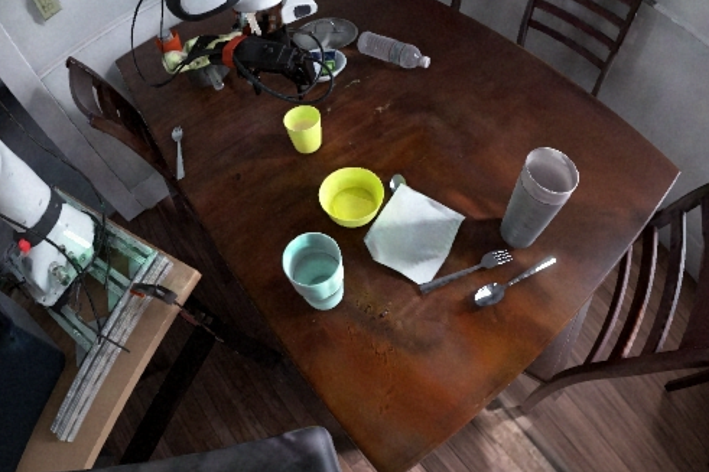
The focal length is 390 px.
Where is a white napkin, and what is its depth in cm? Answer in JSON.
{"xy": [429, 227], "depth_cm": 72.2}
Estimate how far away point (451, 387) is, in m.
0.596
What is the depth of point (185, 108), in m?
0.943
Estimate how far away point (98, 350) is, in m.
0.610
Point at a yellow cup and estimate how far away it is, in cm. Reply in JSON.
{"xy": [309, 134], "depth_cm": 76.7}
